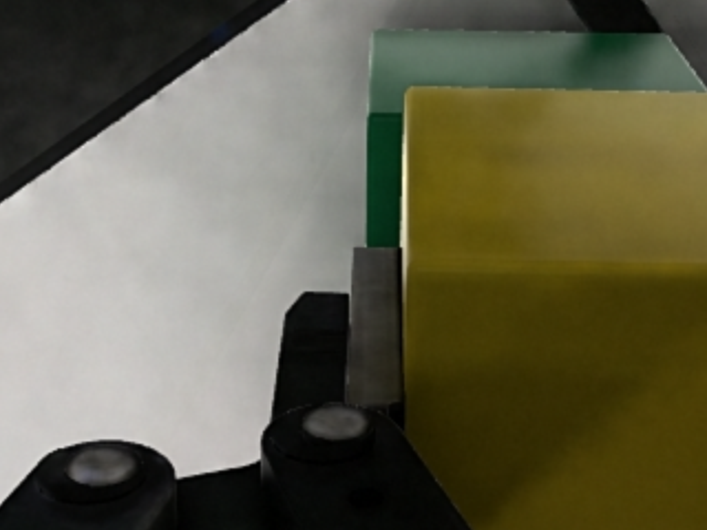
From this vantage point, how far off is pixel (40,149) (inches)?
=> about 40.6in
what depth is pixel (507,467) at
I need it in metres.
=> about 0.136m
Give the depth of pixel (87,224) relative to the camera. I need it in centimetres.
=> about 26.1cm
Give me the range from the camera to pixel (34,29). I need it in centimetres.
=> about 99.9cm
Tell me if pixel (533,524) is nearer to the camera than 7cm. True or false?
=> false
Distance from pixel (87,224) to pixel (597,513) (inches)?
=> about 5.7in
